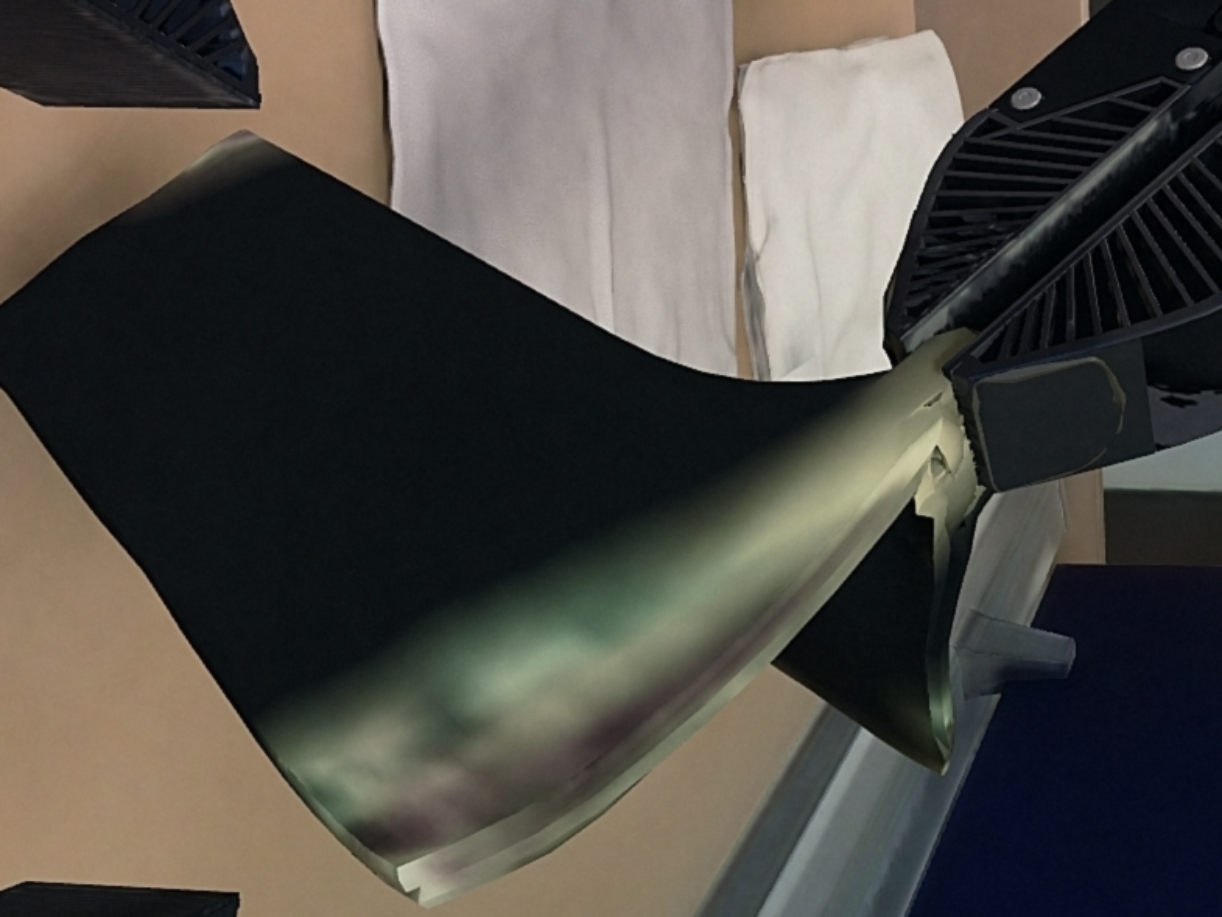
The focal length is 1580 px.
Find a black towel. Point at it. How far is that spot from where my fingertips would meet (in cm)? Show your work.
Where the fingertips would meet: at (215, 547), depth ≈ 19.5 cm
Black towel: at (497, 519), depth ≈ 22.0 cm
Forward = object depth - fingertip depth = 22.0 - 19.5 = 2.5 cm
Right of the fingertips ≈ 3.1 cm
Down from the fingertips ≈ -0.4 cm
Straight-line distance = √(forward² + right² + down²) = √(2.5² + 3.1² + (-0.4)²) = 4.0 cm
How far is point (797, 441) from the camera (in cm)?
21.5
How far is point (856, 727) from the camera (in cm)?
95.5
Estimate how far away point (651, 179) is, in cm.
71.2
